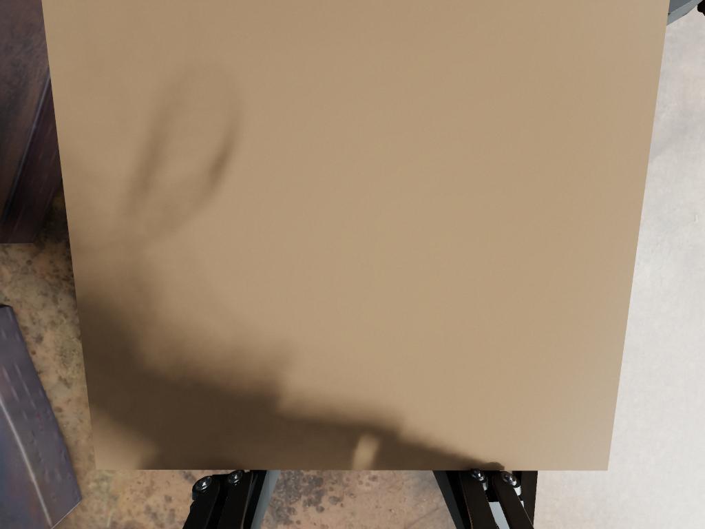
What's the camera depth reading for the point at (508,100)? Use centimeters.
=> 6.9 cm.
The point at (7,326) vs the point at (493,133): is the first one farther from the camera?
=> Yes.
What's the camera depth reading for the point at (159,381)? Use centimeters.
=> 7.7 cm.
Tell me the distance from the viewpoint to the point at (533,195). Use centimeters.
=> 7.2 cm.
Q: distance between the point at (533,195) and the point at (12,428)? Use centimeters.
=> 38.9 cm.
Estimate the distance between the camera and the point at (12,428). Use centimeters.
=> 17.8 cm.
